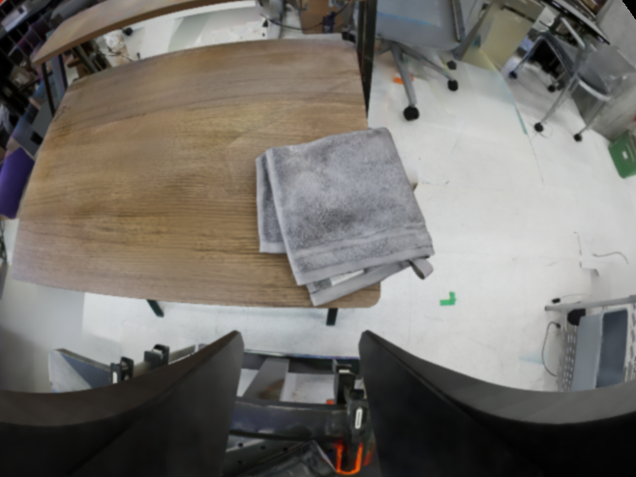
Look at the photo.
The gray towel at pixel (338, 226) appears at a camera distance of 30.0 cm.
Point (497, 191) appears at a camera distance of 115.1 cm.
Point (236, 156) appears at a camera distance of 34.1 cm.
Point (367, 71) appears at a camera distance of 43.3 cm.
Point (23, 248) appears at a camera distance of 28.8 cm.
